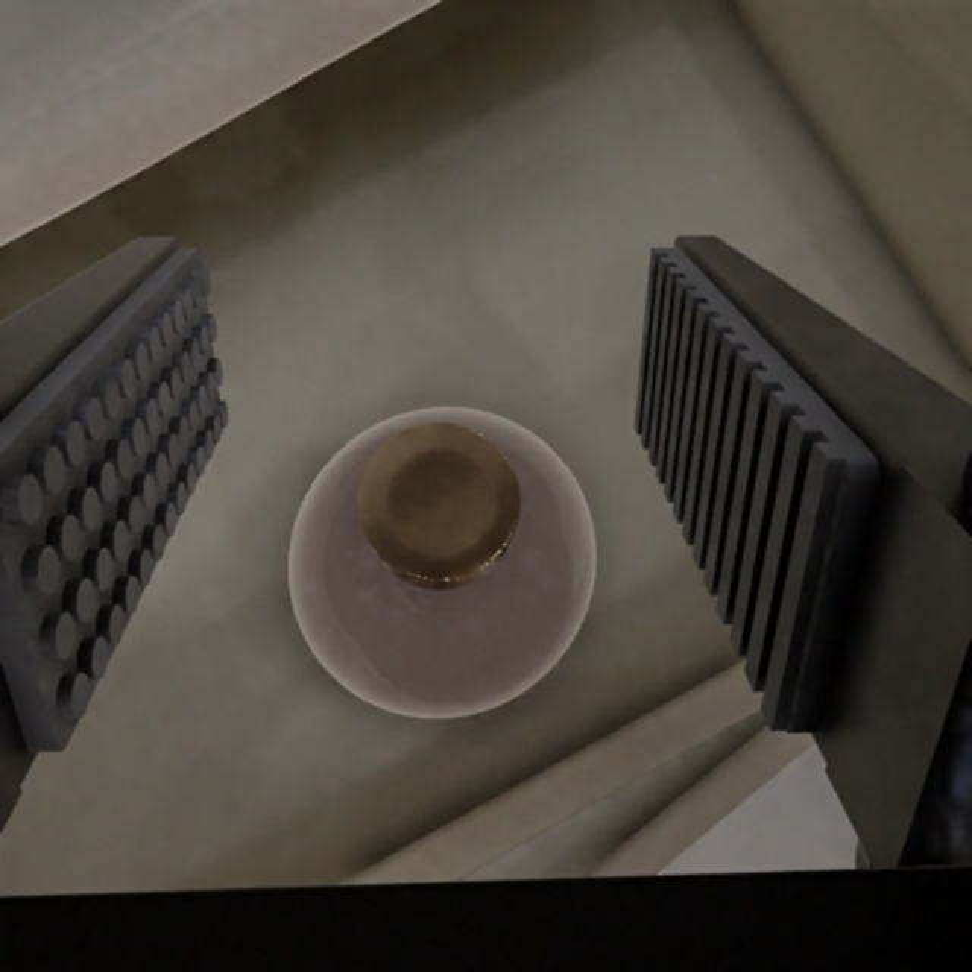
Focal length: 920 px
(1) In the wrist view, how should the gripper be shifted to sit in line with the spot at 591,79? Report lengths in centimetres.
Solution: 5.1 right and 1.1 up
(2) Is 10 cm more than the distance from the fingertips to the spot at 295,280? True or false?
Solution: False
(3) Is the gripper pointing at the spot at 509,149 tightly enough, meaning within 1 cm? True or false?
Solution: False
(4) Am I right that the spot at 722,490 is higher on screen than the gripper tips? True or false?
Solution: False
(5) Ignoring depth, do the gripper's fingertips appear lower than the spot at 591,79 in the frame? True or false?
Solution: True
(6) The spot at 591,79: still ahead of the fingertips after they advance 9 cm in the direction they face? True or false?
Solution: True
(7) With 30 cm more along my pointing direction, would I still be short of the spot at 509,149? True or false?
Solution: False
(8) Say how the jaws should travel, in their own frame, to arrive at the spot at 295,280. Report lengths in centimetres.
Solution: 4.4 left, 4.2 down and 17.8 forward
